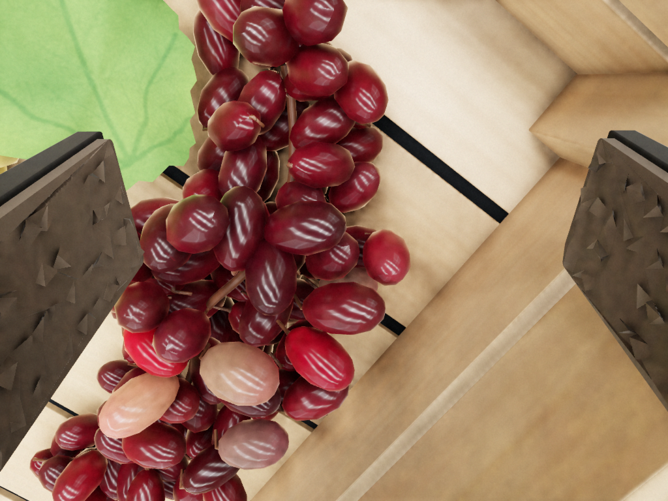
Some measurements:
nearer the camera? the surface at (x=92, y=317) or the surface at (x=252, y=295)
surface at (x=92, y=317)
Checking: how far is the surface at (x=158, y=438) from my camera right now (cm)? Digits only.
18.3
What is the depth value of the surface at (x=156, y=447) (cm)? Digits only.
18.1
